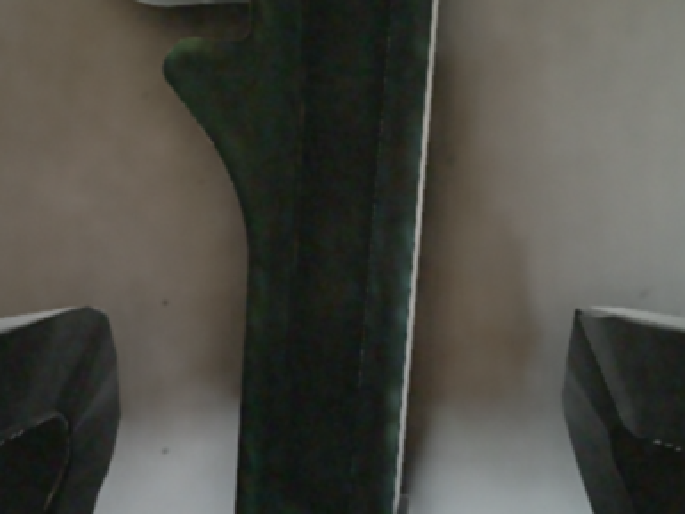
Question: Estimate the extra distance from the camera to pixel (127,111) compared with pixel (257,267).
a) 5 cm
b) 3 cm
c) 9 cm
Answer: b

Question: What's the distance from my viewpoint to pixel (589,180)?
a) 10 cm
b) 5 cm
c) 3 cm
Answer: a

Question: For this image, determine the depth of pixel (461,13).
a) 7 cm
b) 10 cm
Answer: b

